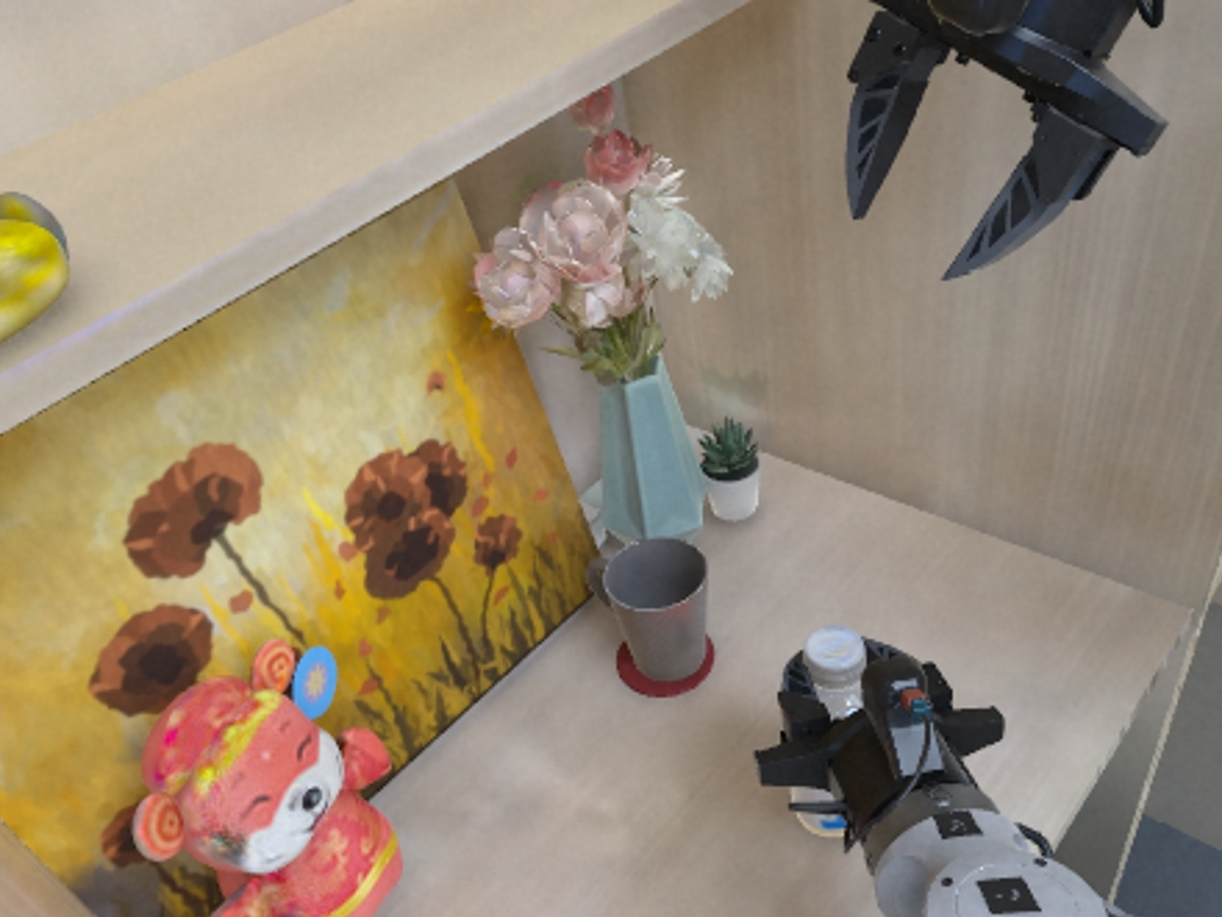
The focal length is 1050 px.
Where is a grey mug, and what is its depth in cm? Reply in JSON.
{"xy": [645, 571], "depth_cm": 91.4}
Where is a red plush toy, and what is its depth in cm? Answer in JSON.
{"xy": [262, 829], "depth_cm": 67.8}
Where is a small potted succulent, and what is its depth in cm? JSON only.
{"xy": [734, 476], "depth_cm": 101.8}
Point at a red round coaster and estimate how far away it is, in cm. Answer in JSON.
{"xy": [665, 690], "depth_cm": 90.8}
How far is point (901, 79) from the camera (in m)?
0.488
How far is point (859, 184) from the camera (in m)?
0.522
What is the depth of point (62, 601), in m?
0.665
